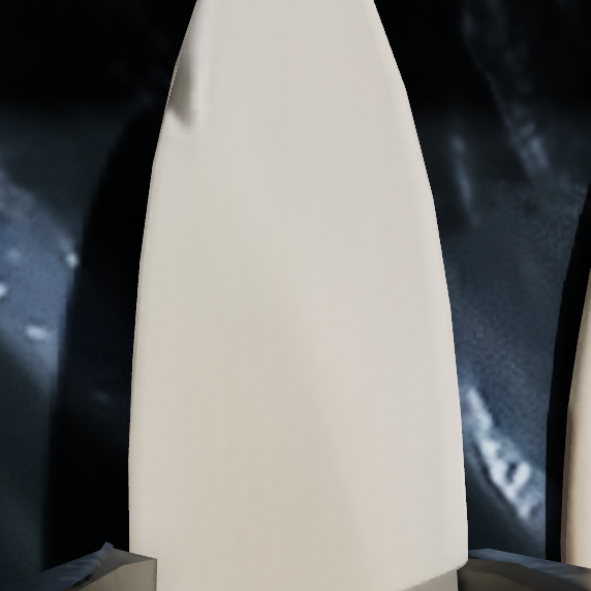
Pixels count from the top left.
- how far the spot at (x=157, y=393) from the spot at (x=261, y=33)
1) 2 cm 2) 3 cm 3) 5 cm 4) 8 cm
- 2
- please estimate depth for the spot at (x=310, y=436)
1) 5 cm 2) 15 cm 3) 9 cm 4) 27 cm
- 3
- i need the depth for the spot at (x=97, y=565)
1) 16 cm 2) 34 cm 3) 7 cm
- 3
